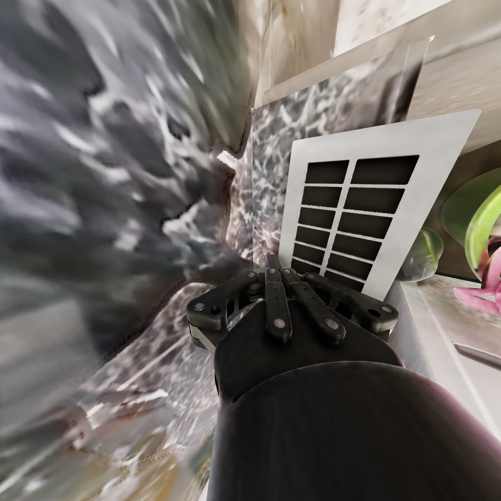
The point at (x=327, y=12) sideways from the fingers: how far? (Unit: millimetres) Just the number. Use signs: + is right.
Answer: 76
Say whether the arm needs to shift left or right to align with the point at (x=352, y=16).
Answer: right
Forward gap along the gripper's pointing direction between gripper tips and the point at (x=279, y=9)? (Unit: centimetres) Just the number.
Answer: 5.1
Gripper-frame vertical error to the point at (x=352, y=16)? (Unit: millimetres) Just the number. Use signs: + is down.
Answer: -296
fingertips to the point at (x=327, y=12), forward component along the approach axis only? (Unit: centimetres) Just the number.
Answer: 12.8
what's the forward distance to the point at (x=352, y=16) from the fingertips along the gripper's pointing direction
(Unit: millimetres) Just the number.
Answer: 146
